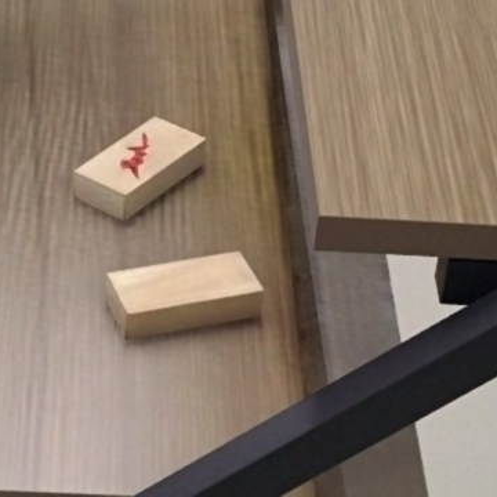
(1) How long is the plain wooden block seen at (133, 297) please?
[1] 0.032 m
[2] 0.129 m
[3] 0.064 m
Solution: [3] 0.064 m
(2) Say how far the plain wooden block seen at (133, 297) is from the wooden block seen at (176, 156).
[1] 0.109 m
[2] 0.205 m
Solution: [1] 0.109 m
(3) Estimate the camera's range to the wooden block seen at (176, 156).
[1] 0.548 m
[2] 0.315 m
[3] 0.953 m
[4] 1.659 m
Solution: [3] 0.953 m
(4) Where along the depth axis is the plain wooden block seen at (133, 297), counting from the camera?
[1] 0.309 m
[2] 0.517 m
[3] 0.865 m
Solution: [3] 0.865 m
